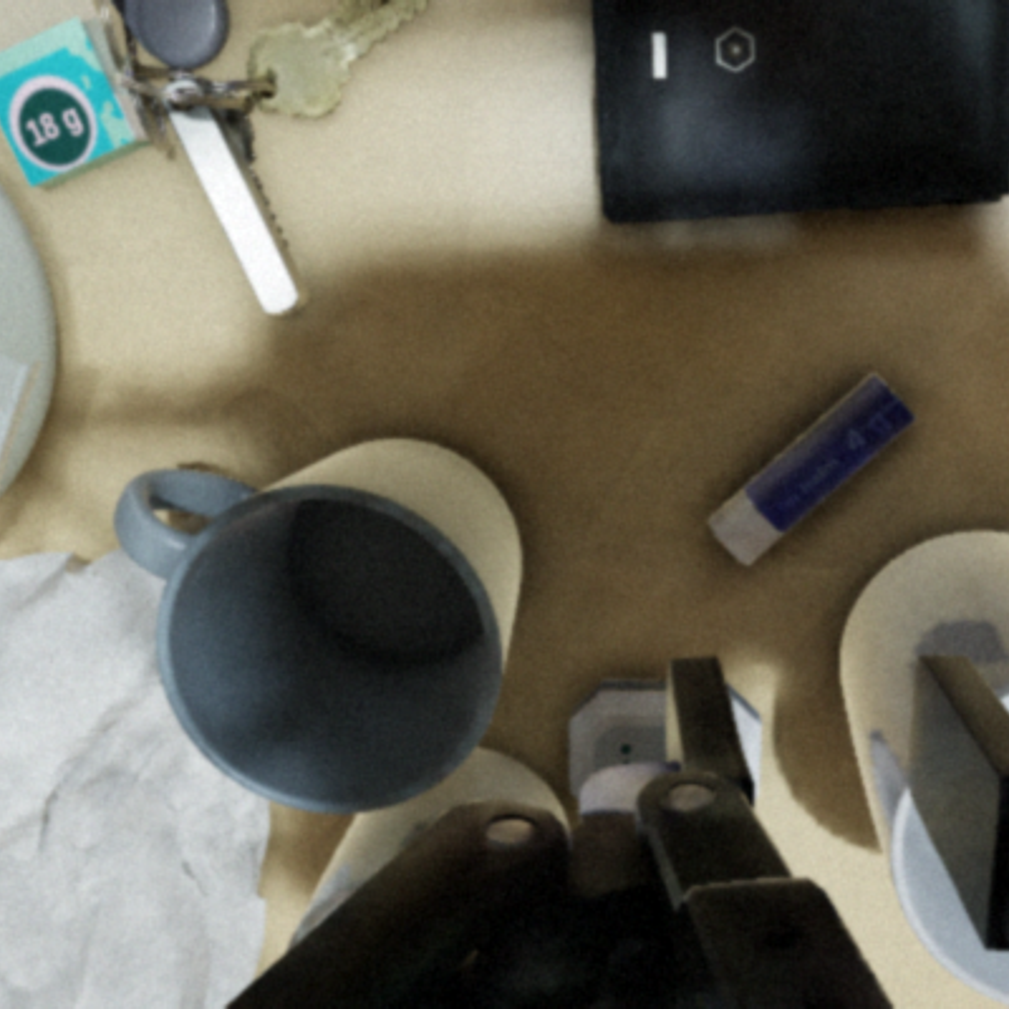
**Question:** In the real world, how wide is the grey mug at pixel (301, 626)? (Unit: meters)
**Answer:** 0.092

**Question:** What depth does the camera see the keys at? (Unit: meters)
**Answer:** 0.347

